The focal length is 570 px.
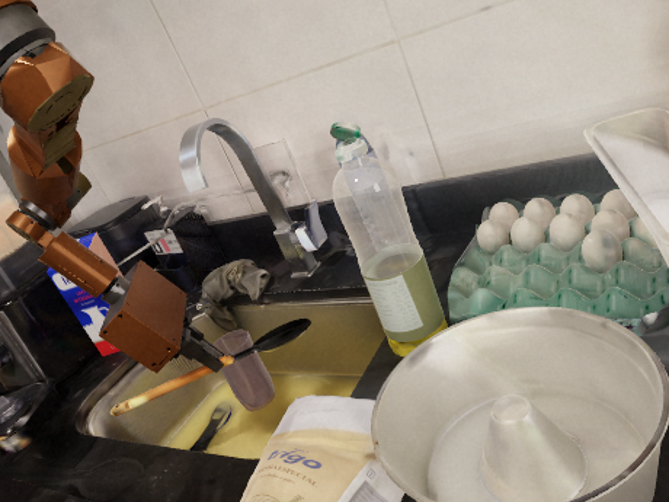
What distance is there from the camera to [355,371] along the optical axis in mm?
933

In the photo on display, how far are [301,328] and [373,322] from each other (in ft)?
0.425

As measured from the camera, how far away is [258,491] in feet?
1.478

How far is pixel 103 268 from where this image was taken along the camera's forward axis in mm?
694

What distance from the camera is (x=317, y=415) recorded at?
552 millimetres

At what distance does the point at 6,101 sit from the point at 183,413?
0.747 metres

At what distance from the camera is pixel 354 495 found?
45.8 centimetres

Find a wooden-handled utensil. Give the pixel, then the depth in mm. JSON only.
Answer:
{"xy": [285, 331], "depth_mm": 803}

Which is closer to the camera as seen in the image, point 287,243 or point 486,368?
point 486,368

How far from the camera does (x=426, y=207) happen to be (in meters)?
0.894

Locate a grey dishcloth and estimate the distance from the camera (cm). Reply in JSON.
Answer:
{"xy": [230, 277], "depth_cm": 100.9}

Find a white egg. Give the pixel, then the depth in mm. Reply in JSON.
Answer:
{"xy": [490, 232], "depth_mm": 739}

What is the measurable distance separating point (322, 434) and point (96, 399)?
1.702 ft

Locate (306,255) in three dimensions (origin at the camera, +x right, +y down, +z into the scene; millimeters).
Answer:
(-47, 7, 955)

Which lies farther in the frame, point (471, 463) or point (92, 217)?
point (92, 217)

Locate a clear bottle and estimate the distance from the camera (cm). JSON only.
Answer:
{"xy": [380, 214], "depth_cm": 57.4}

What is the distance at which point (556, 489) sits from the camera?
0.432 metres

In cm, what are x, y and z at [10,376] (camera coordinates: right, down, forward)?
(-54.2, 20.9, 95.8)

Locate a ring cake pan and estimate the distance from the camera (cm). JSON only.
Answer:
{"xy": [466, 412], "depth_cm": 54.7}

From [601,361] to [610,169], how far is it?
198mm

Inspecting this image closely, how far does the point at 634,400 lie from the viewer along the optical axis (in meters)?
0.455

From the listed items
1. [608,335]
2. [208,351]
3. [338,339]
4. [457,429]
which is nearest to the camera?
[608,335]
